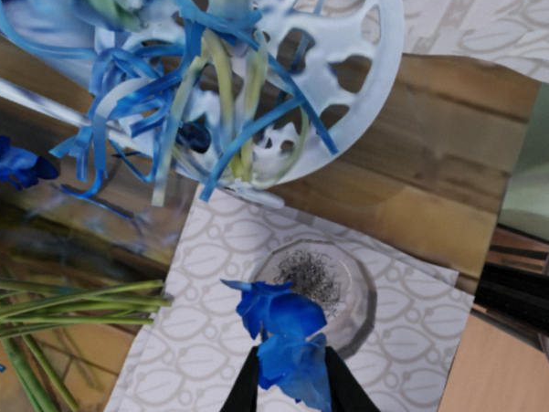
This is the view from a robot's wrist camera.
Q: Can you tell if the white ornate metal plant stand at [330, 48] is more than 5 cm away from the camera?
A: yes
Q: Does the blue flower at [315, 392] fall at a range of less than 3.4 cm from the camera?
A: no
Q: Estimate the distance from the camera to the patterned paper sheet at [444, 277]. [cm]
A: ~16.3 cm
Q: I'm trying to figure out if point [496, 311] or point [232, 160] is closer to the camera. Which?
A: point [232, 160]
Q: Any idea how far the patterned paper sheet at [444, 277] is from the white ornate metal plant stand at [330, 48] in cm?
A: ~22.0 cm
Q: How far away from the viewer does point [339, 22] sit in cm?
A: ~11.8 cm
Q: distance point [258, 314] and the blue flower at [315, 392]
[cm]
A: ~4.7 cm
